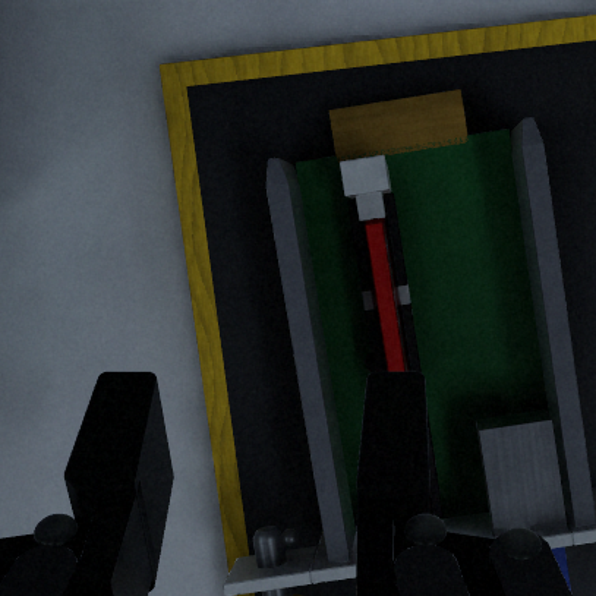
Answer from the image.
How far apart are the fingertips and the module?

11.5cm.

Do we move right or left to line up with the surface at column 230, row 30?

Left.

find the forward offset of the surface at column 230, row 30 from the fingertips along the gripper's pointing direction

16.3cm.

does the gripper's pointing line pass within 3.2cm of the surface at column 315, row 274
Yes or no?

No.

